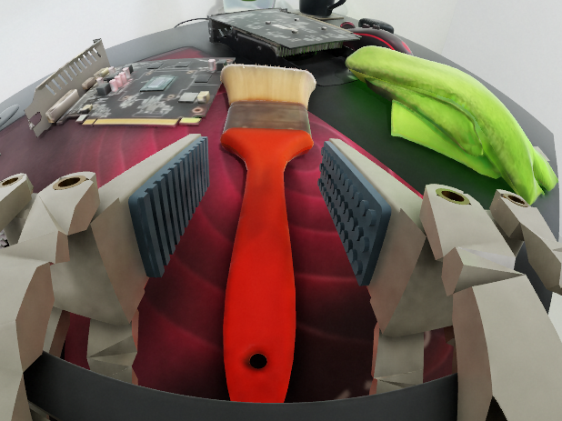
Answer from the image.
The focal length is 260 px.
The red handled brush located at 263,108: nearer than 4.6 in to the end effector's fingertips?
Yes

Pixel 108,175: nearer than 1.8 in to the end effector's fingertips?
No

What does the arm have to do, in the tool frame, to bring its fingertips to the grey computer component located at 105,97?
Left: 5.5 in, up: 1.2 in, forward: 4.3 in

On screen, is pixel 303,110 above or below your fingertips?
Above

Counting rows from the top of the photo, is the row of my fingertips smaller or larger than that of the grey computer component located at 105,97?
Larger

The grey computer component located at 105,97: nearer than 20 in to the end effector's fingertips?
Yes

